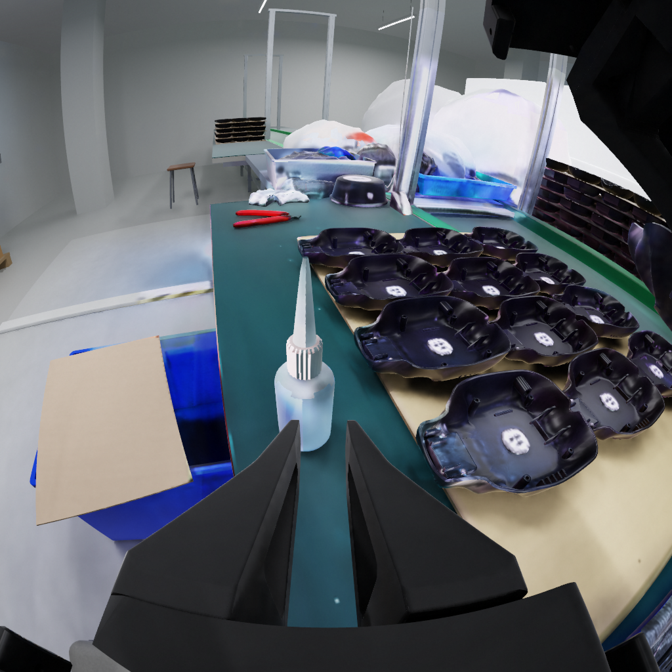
I need to know which of the spot at (346, 165) and the blue parts bin seen at (497, 187) is farther from the camera.
the blue parts bin seen at (497, 187)

Is the cardboard seen at (96, 420) more than 44 cm from where the picture was taken?
yes

How far is the spot at (628, 510) from me, looking through this camera?
15 cm

Camera-to-spot at (329, 285) range?
33 cm

What's the range from the camera to the spot at (649, 499)?
15 cm

Checking: how far is the spot at (170, 359) from my camera right now?
88 cm

Compute the norm of the vector from the cardboard seen at (96, 420) to the blue parts bin seen at (497, 187).
120 cm

